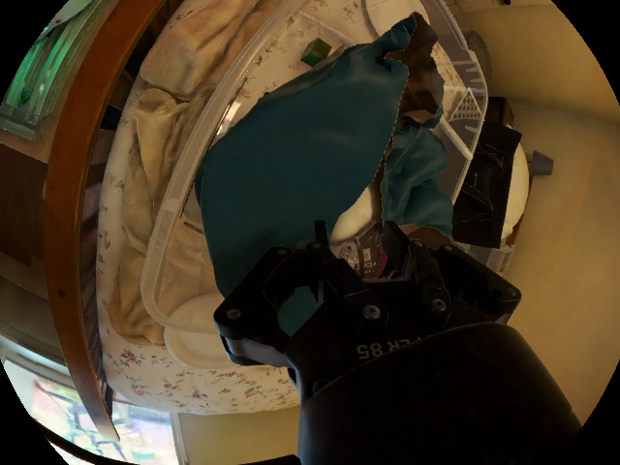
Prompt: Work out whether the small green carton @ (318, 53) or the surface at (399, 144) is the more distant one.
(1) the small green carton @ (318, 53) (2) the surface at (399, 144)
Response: (1)

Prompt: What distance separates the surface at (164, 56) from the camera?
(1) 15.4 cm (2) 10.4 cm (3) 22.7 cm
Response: (3)

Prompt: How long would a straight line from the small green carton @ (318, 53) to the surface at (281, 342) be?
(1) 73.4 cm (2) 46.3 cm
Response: (2)

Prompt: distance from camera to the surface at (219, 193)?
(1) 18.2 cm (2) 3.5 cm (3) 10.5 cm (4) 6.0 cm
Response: (1)

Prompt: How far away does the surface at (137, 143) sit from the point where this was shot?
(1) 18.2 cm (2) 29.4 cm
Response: (2)

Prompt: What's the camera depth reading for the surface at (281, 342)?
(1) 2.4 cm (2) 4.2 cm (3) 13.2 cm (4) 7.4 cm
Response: (4)

